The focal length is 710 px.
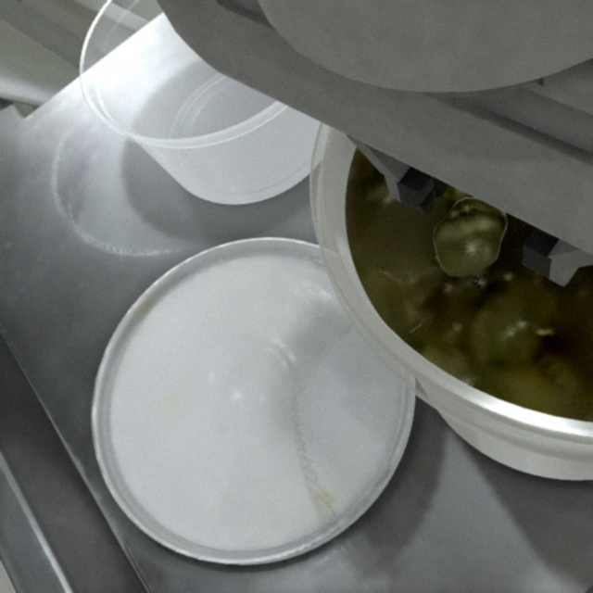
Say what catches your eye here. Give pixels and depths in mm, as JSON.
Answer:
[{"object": "white round lid", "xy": [260, 420], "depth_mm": 393}, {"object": "pickle slice", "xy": [483, 231], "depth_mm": 241}]

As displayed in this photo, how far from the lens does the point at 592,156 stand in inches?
5.73

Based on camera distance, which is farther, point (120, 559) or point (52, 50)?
point (52, 50)

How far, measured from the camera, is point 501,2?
0.324 ft

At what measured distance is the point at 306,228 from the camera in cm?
44.7

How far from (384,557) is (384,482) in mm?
37

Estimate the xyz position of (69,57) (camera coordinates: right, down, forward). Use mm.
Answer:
(-225, -237, 701)

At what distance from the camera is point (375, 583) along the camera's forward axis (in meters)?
0.351

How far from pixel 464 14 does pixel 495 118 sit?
0.058 meters

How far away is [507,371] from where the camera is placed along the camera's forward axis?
0.226 meters

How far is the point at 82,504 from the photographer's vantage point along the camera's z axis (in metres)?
0.377

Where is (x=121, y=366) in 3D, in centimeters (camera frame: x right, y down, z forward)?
(-10.6, 4.2, 42.9)

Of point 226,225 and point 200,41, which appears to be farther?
point 226,225

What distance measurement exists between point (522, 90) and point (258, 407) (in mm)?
282

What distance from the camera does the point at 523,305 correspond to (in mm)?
237

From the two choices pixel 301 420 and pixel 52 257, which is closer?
pixel 301 420

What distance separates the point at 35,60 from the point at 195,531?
0.469 metres

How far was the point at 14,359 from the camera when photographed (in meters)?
0.449
